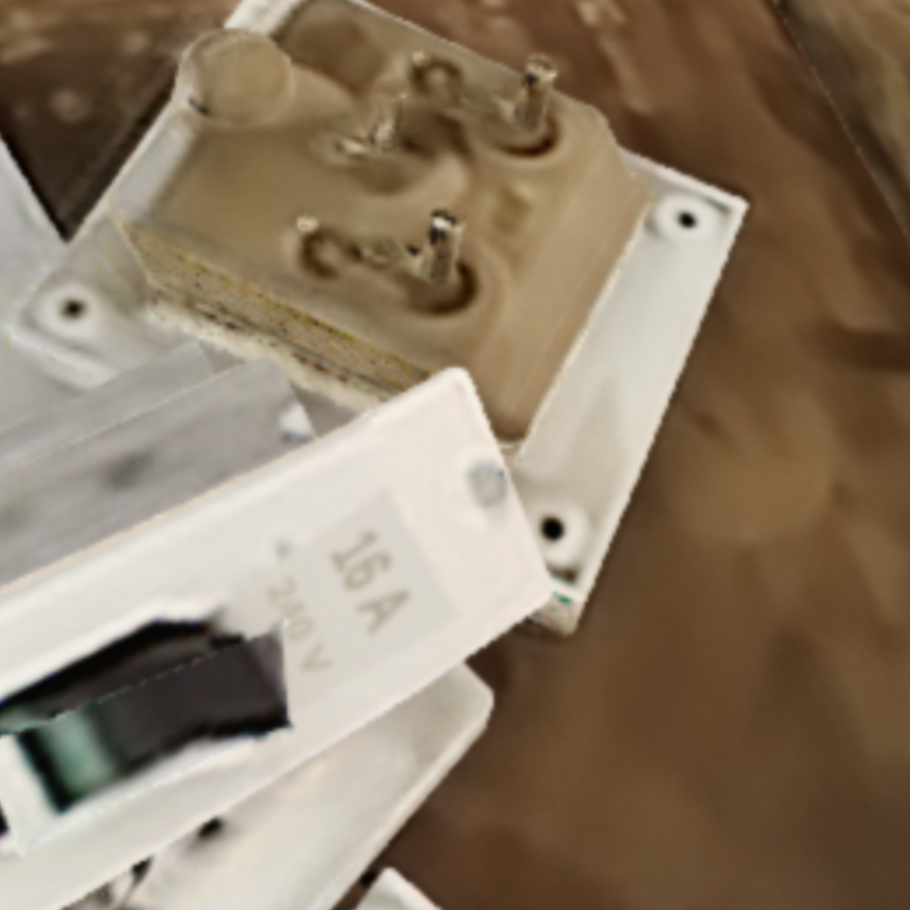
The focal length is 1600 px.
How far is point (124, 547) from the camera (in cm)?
12.5
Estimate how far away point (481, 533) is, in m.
0.142
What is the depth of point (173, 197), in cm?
17.4
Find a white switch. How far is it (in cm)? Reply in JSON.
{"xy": [85, 698], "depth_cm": 12.1}
